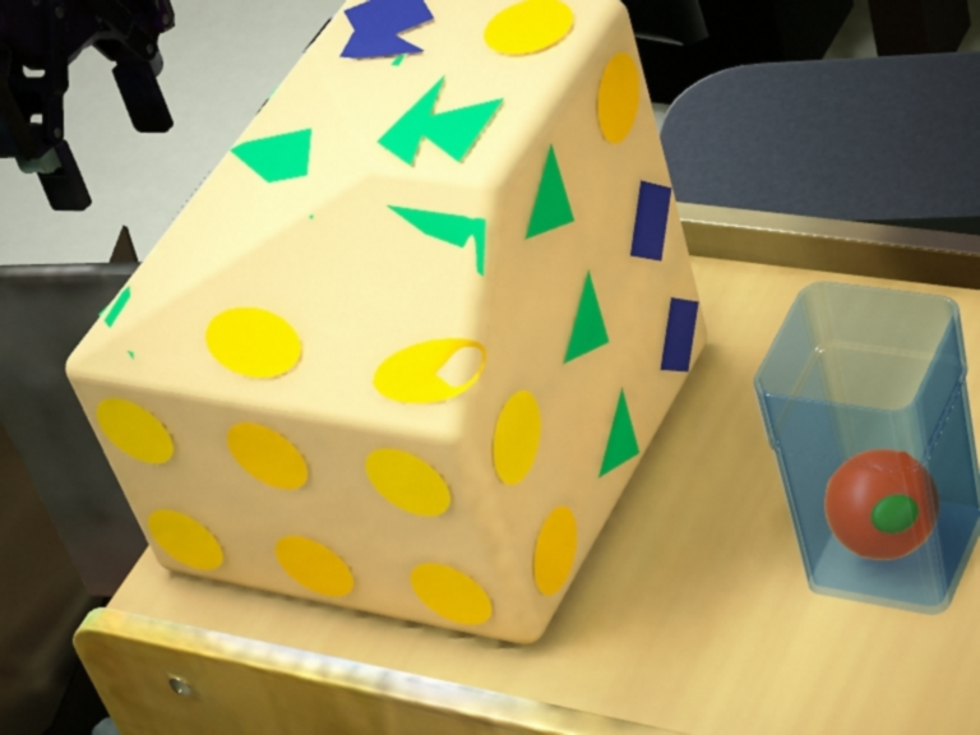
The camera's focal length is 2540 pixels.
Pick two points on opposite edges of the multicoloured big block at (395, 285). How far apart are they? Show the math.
Physical size ≈ 20.4 cm
Edges: (205, 179), (655, 432)
Size in pixels = √((655 − 205)² + (432 − 179)²) = 516 px
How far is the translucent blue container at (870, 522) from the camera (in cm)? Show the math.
Physical size ≈ 12.0 cm
Edges: (850, 284), (886, 607)
Size in pixels = √((886 − 850)² + (607 − 284)²) = 325 px
Depth = focal length × physical size / size in pixels = 2540 × 12.0 / 325 = 93.8 cm
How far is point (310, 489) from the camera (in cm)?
94.3
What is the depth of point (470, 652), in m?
0.967
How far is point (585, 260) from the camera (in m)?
0.942
